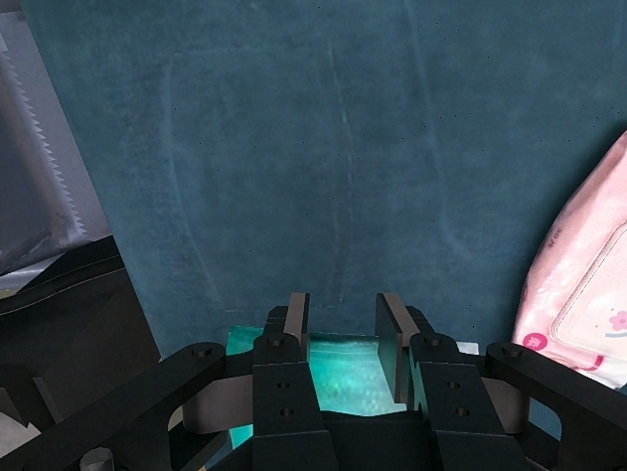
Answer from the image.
Q1. In this picture, how far from the camera is the surface at (477, 229)?
[1] 30.1 centimeters [2] 52.4 centimeters
A1. 1

Q2. In this picture, how far from the camera is the surface at (271, 98)?
[1] 96.3 centimeters [2] 14.8 centimeters [3] 27.7 centimeters [4] 51.6 centimeters
A2. 3

Q3. In this picture, how far from the camera is the surface at (480, 402)?
[1] 4.2 centimeters [2] 16.3 centimeters [3] 8.3 centimeters [4] 2.1 centimeters
A3. 3

Q4. In this picture, how far from the camera is the surface at (151, 84)?
[1] 18.5 centimeters [2] 28.1 centimeters
A4. 2

Q5. In this picture, how far from the camera is the surface at (536, 50)?
[1] 24.9 centimeters [2] 46.3 centimeters [3] 13.4 centimeters
A5. 1

